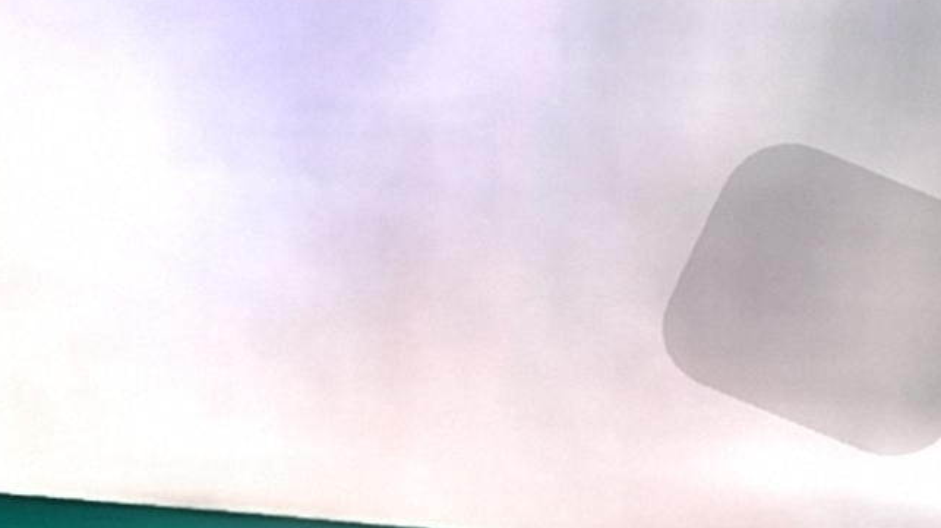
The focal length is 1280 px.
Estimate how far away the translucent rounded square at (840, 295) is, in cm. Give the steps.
Actual size ≈ 3.6 cm
Opposite edges: (788, 420), (889, 178)
Apparent size = √((889 − 788)² + (420 − 178)²) = 262 px
Distance = focal length × actual size ÷ apparent size = 1280 × 3.6 ÷ 262 = 17.6 cm
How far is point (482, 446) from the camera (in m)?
0.193
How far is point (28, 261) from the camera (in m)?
0.193
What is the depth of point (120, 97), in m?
0.184
